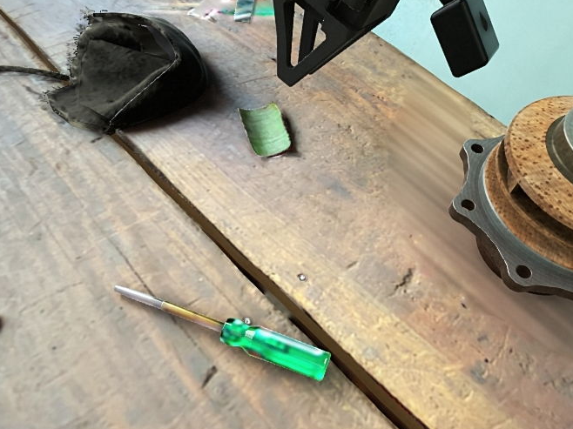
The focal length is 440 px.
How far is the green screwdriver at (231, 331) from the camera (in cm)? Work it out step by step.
Physical size ≈ 18.3 cm
Opposite edges: (114, 288), (326, 366)
Apparent size = √((326 − 114)² + (366 − 288)²) = 226 px
Depth = focal length × physical size ÷ apparent size = 440 × 18.3 ÷ 226 = 35.6 cm
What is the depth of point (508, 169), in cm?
33.5
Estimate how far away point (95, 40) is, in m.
0.495
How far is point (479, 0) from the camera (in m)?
0.275
